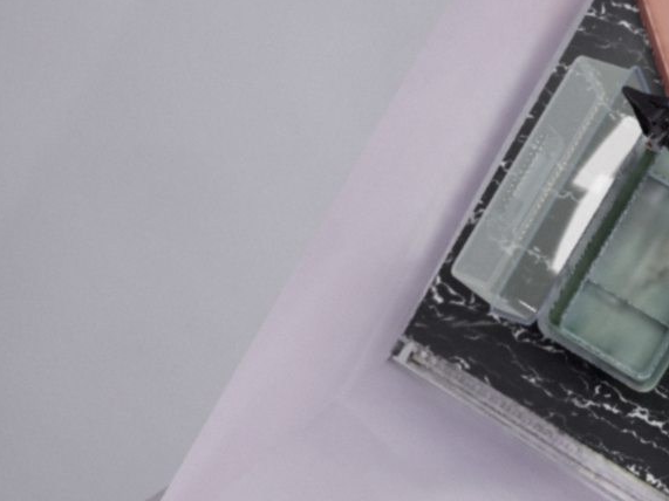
Estimate the camera's range to the surface at (x=437, y=289). Measure in feet. Just the number.
4.7
Seen from the camera, which is farther off, the surface at (x=618, y=477) or the surface at (x=657, y=98)?
surface at (x=618, y=477)
The surface at (x=650, y=87) — depth? Measure in feet. Just the number.
4.4
Checking: how far is the surface at (x=555, y=364) from my camera right now? Measure in feet. Just the number.
4.5
